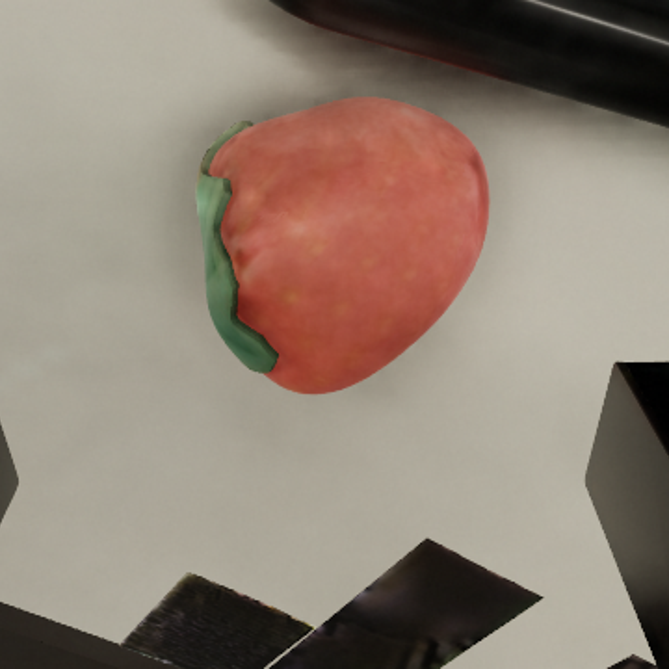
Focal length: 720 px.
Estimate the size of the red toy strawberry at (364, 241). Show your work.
True size ≈ 5.0 cm
Opposite edges: (204, 259), (486, 229)
Apparent size = √((486 − 204)² + (259 − 229)²) = 284 px
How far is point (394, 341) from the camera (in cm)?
12.4
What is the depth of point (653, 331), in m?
0.177
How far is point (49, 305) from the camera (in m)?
0.175
